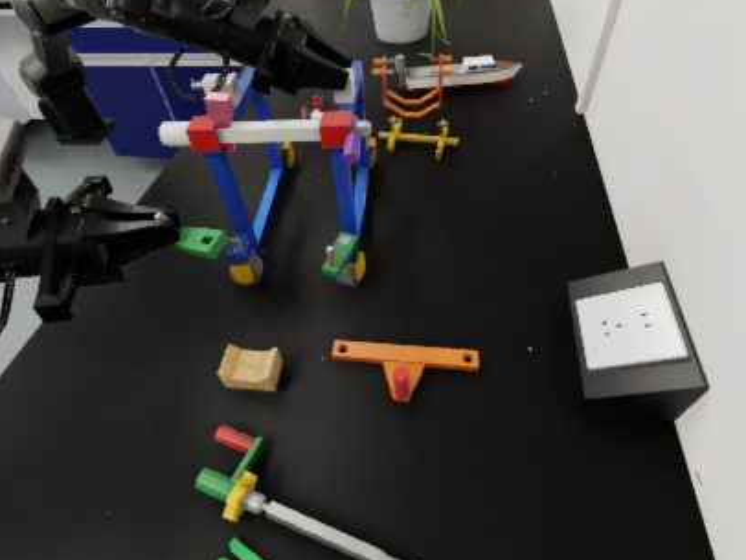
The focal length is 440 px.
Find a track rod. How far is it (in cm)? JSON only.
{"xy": [403, 371], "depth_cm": 44.0}
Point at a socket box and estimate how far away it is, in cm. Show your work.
Position in the image: (623, 329)
Opposite edges: (615, 271), (649, 418)
Apparent size = sqrt((649 - 615)^2 + (418 - 271)^2) = 151 px
Actual size ≈ 15.4 cm
Depth = focal length * actual size / apparent size = 440 * 15.4 / 151 = 44.9 cm
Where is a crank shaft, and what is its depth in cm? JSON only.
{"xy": [212, 481], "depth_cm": 39.6}
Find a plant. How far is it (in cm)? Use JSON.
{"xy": [408, 11], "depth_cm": 102.7}
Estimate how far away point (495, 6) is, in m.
1.216
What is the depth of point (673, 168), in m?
0.479
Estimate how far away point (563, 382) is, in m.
0.469
